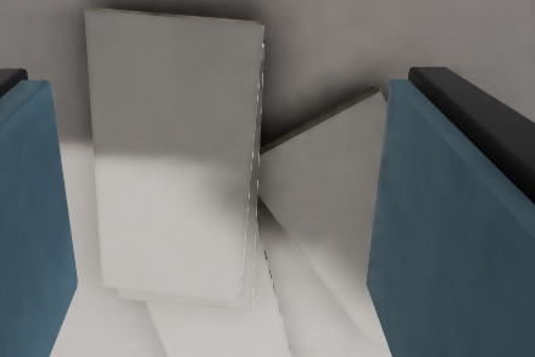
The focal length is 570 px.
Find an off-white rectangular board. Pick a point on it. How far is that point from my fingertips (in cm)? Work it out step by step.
Where the fingertips would meet: pixel (218, 189), depth ≈ 7.0 cm
Off-white rectangular board: pixel (170, 240), depth ≈ 13.9 cm
Forward = object depth - fingertip depth = 13.9 - 7.0 = 6.9 cm
Right of the fingertips ≈ -1.2 cm
Down from the fingertips ≈ 1.6 cm
Straight-line distance = sqrt(forward^2 + right^2 + down^2) = sqrt(6.9^2 + (-1.2)^2 + 1.6^2) = 7.2 cm
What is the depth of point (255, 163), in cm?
12.8
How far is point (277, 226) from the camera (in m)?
0.148
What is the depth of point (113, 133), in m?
0.126
